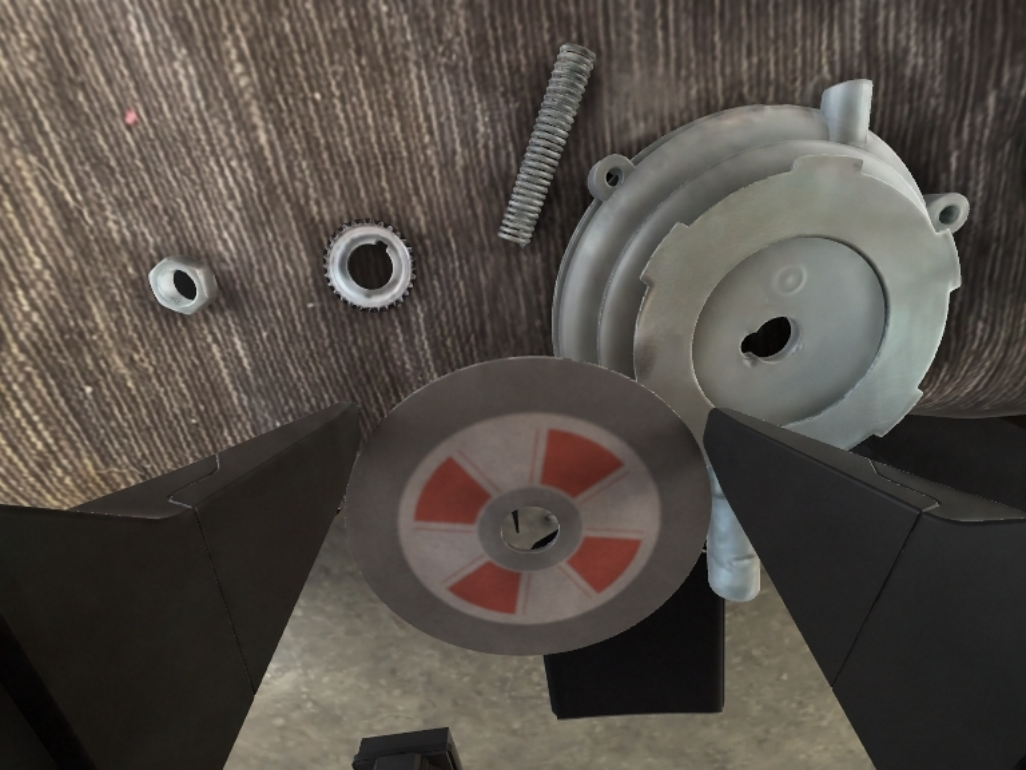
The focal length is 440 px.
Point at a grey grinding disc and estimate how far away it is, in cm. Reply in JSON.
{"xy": [488, 435], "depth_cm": 10.8}
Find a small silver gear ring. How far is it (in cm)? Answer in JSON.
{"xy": [378, 280], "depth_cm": 17.0}
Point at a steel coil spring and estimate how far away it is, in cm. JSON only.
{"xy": [575, 67], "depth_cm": 14.2}
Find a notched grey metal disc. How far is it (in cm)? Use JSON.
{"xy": [846, 191], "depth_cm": 13.0}
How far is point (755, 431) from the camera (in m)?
0.091
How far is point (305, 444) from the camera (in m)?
0.080
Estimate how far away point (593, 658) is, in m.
0.559
